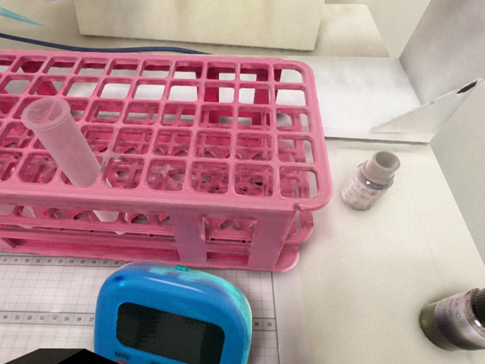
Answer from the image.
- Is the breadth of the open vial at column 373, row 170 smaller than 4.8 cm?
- Yes
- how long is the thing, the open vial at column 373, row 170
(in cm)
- Somewhere around 4.3 cm.
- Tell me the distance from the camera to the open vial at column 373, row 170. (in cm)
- 16.4 cm, roughly.
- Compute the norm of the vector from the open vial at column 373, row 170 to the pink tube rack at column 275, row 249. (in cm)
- Approximately 7.7 cm.
